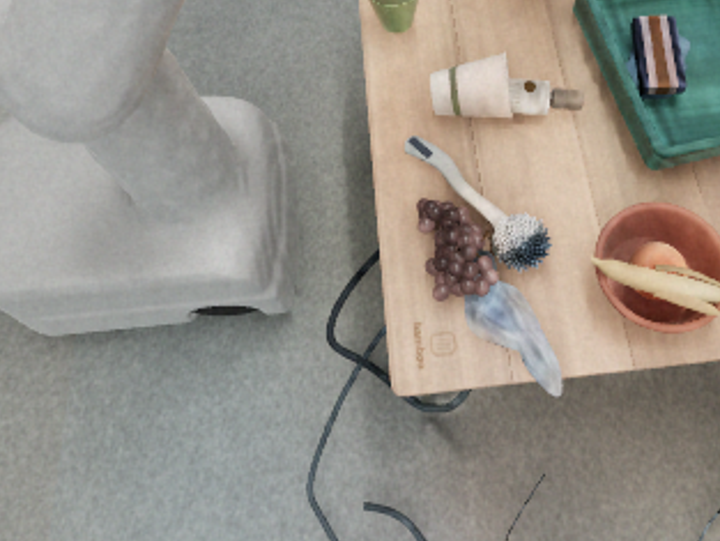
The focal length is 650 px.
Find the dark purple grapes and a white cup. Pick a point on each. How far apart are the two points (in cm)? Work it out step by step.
Dark purple grapes: pixel (456, 252), depth ≈ 82.6 cm
White cup: pixel (456, 90), depth ≈ 89.6 cm
Difference in the image plane ≈ 21.4 cm
Depth difference = 89.6 - 82.6 = 7.0 cm
Straight-line distance = √(difference in the image plane² + depth difference²) = √(21.4² + 7.0²) = 22.5 cm
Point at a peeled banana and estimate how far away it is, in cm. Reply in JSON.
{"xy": [633, 277], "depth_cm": 76.0}
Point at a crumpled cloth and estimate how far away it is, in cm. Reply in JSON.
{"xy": [525, 334], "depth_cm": 80.4}
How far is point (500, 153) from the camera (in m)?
0.93
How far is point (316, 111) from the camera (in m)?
1.49
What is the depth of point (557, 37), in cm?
101.2
